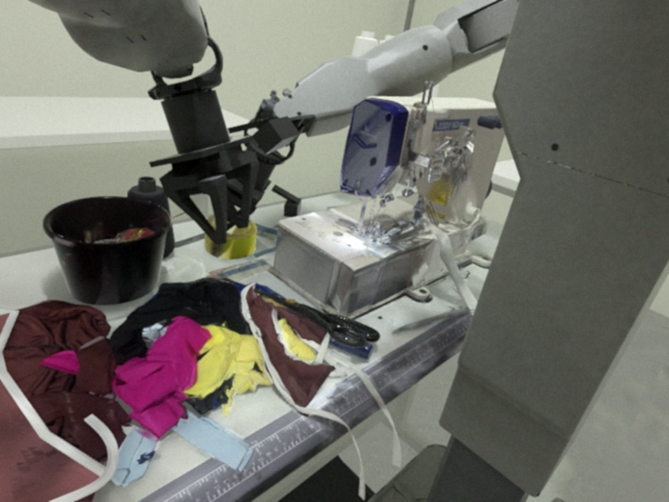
- Not the pixel distance, the real one: how far is the sewing machine located at (415, 139) from the pink fabric scraps located at (160, 378)? Measure in inches.
- 18 in
- Need to know how much deeper the black fabric scraps located at (165, 307) is than the pink fabric scraps located at (160, 378). Measure in inches.
- 4 in
- How far from the camera would you say pixel (223, 462) is? Measure in inches.
- 17 in
- How far back from the lens is the black bucket located at (93, 279)? Measure in inches.
- 23 in
- Can you tell how far pixel (128, 354) is from the camera? Measure in inches.
- 20 in
- Pixel (503, 301) or the sewing machine located at (415, 139): which one is farther away from the camera?
- the sewing machine located at (415, 139)
- Find the depth of the black scissors located at (351, 329). Measure in inches.
- 24 in
- Calculate the distance from pixel (503, 301) to the black fabric scraps located at (165, 307). Measure in inches.
- 17 in
